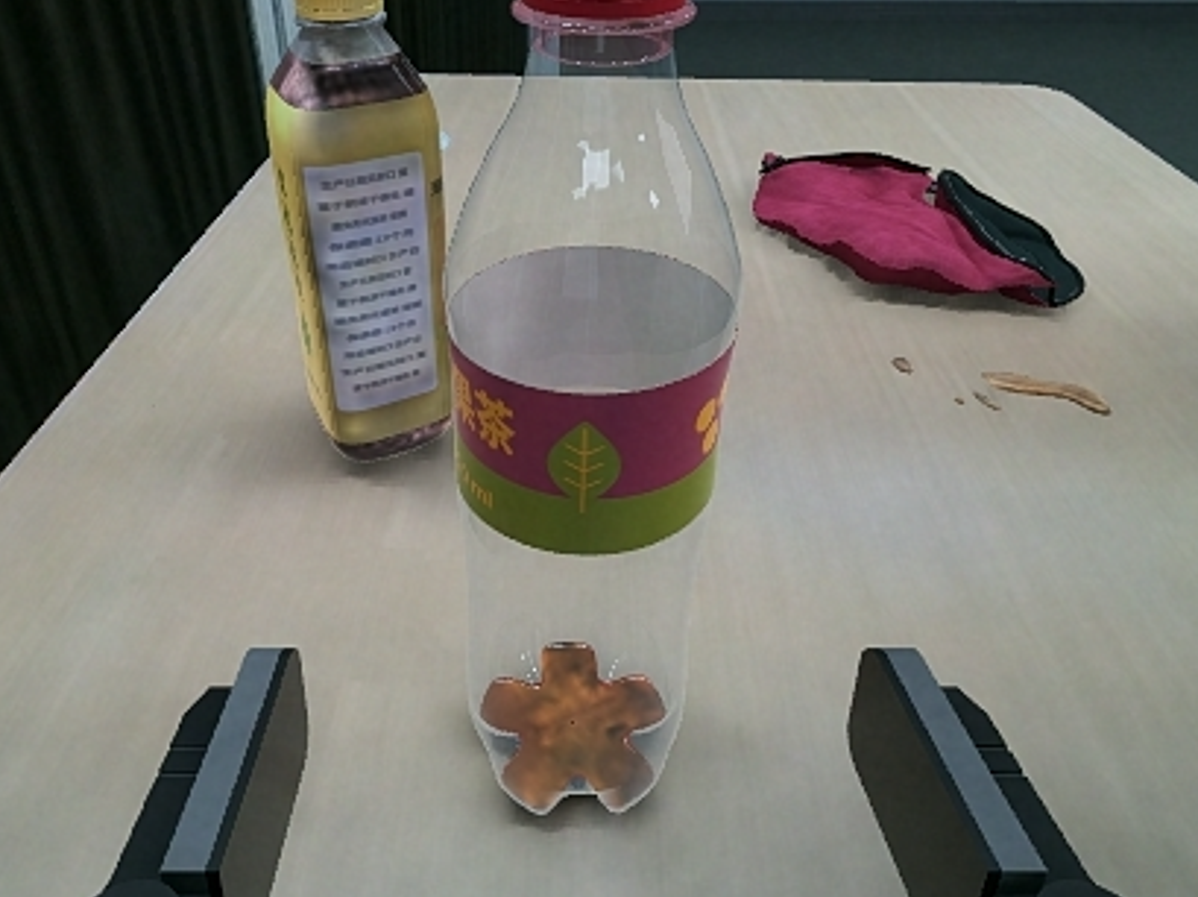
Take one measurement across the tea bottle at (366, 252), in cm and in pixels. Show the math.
Physical span: about 17.7 cm
Opposite edges: (341, 20), (389, 457)
Span in the image = sqrt((389 - 341)^2 + (457 - 20)^2) = 440 px
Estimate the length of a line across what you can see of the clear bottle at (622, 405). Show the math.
Physical span: about 5.7 cm
Opposite edges: (454, 405), (722, 405)
Span in the image = 722 - 454 = 268 px
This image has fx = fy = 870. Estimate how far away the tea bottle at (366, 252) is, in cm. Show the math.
Depth = focal length * physical span / span in the image = 870 * 17.7 / 440 = 35.0 cm
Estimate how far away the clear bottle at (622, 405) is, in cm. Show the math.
Depth = focal length * physical span / span in the image = 870 * 5.7 / 268 = 18.5 cm
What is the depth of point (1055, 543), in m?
0.342
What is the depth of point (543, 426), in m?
0.171
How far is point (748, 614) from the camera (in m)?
0.315
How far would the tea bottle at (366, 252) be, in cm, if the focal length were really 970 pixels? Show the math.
Depth = focal length * physical span / span in the image = 970 * 17.7 / 440 = 39.0 cm
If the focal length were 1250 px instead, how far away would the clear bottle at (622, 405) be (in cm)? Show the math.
Depth = focal length * physical span / span in the image = 1250 * 5.7 / 268 = 26.6 cm
